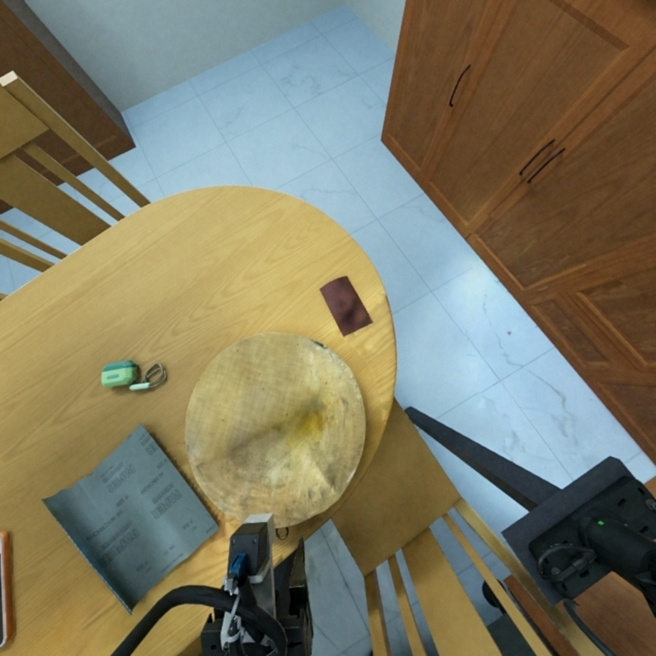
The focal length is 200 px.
For the grey sandpaper sheet at (125,499) and the surface at (551,318), whose distance to the camera is larger? -> The surface at (551,318)
How far apart, point to point, are the brown sandpaper sheet at (345,313) and the surface at (79,418)? -> 57.2 centimetres
Depth estimate for the surface at (79,418), please. -> 39.0 centimetres
Check whether the distance from the camera to the wooden chair at (375,529) is below 40 centimetres. Answer yes or no. -> No
